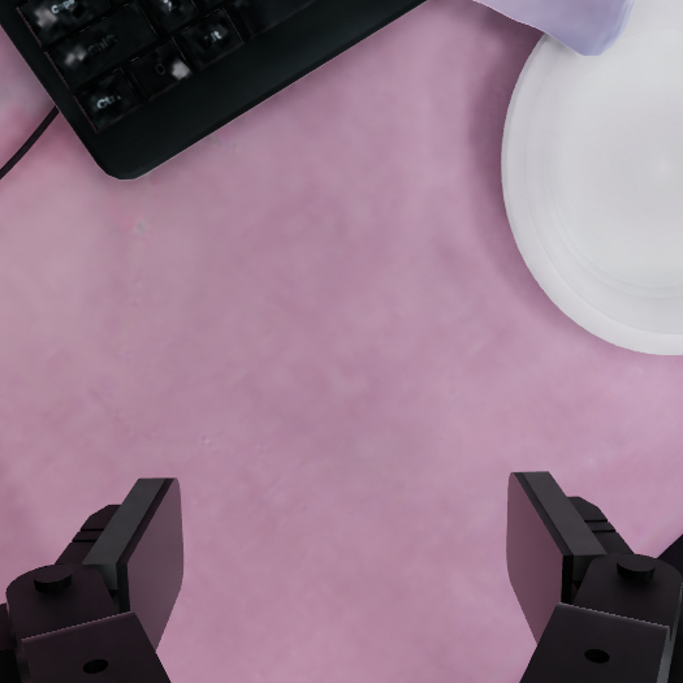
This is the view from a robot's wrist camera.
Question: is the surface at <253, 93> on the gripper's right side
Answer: No.

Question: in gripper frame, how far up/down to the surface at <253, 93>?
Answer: Go 0.097m up.

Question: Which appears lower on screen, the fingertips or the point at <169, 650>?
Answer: In the picture, the point at <169, 650> appears lower than the fingertips.

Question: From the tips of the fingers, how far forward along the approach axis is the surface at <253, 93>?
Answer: 0.215m more.

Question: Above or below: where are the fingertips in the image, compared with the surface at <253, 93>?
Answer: In the image, the fingertips are below the surface at <253, 93>.

